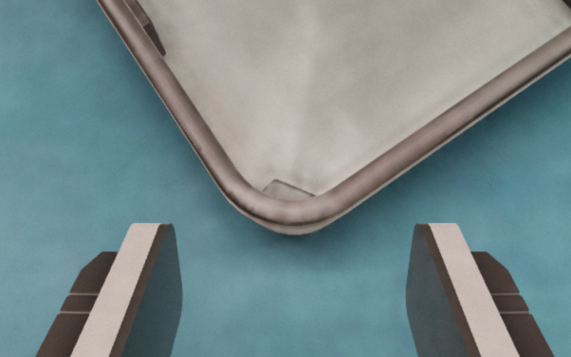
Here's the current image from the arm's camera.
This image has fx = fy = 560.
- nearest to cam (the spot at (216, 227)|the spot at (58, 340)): The spot at (58, 340)
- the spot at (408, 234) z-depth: 16.8 centimeters
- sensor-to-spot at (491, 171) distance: 17.3 centimeters
